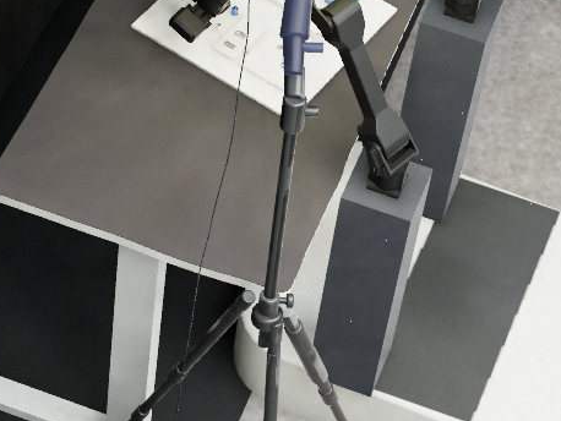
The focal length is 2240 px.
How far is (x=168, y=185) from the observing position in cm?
418.3

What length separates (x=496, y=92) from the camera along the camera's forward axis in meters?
5.456

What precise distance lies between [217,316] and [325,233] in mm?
303

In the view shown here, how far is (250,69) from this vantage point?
4365mm

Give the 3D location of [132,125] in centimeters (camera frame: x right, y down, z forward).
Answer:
(-28.0, -16.2, 426.6)

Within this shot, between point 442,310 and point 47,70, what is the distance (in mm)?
1192

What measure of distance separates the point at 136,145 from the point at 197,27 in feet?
0.836

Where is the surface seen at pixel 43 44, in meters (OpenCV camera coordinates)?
(-0.571, -0.400, 5.405)

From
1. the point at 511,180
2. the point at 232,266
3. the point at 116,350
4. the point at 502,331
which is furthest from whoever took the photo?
the point at 511,180

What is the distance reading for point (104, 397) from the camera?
479.3 centimetres

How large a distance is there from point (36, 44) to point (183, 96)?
1164 millimetres

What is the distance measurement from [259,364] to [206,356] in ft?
0.576

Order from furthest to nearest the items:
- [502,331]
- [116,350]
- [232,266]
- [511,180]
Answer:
[511,180] → [502,331] → [116,350] → [232,266]

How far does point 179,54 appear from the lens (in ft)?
14.388

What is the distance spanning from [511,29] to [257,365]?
51.28 inches

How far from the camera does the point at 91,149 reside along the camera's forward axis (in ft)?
13.838

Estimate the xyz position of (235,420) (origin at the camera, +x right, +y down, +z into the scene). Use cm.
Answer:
(-9.5, 44.5, 478.9)

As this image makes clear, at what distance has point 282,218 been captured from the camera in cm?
375.4

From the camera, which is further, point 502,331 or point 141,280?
point 502,331

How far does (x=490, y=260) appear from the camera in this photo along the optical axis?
4.901 meters

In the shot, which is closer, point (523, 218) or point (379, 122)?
point (379, 122)

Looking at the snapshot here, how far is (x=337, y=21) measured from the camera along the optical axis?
4018mm
